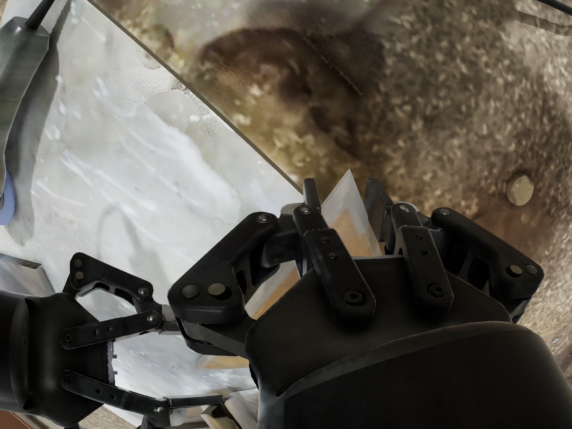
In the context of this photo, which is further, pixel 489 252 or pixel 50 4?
pixel 50 4

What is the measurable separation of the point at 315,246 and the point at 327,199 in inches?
2.69

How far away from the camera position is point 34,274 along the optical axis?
11.72 inches

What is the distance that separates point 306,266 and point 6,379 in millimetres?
160

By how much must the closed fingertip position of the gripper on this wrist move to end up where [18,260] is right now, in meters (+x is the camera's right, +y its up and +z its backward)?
(-0.427, -0.081, -0.135)

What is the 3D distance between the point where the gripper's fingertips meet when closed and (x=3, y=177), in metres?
0.348

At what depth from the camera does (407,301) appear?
8.0 centimetres

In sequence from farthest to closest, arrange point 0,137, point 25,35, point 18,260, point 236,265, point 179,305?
point 18,260, point 0,137, point 25,35, point 236,265, point 179,305

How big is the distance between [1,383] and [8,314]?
3.8 cm

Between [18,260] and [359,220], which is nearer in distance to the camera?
[359,220]

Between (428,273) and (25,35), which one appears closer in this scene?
(428,273)

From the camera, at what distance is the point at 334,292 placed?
0.077 m

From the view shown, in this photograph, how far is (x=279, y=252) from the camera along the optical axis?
0.411 feet

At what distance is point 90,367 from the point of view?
5.11 inches

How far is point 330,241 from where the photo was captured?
98 millimetres

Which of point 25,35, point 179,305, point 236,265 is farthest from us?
point 25,35

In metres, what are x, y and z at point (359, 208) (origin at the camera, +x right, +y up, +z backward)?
(0.040, 0.003, -0.157)

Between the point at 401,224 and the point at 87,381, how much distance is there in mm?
181

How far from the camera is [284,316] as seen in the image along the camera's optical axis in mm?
78

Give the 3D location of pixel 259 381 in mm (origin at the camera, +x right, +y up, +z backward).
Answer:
(-6, -41, -64)

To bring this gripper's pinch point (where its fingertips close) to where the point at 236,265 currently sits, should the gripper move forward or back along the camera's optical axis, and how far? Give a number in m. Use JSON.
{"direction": "back", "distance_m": 0.071}

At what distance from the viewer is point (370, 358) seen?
41mm

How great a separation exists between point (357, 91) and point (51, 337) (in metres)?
0.253

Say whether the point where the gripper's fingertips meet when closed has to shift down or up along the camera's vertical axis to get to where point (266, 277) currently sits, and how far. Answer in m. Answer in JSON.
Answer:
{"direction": "down", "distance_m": 0.040}

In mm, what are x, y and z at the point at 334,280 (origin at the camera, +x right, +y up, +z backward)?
(14, -19, -81)

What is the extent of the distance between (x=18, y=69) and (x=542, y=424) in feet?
1.098

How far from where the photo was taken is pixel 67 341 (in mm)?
125
